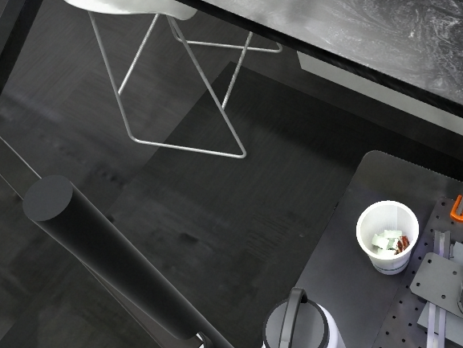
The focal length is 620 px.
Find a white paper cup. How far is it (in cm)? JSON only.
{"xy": [395, 214], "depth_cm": 94.3}
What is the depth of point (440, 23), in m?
1.12
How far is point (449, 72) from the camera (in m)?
1.06
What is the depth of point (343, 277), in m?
0.98
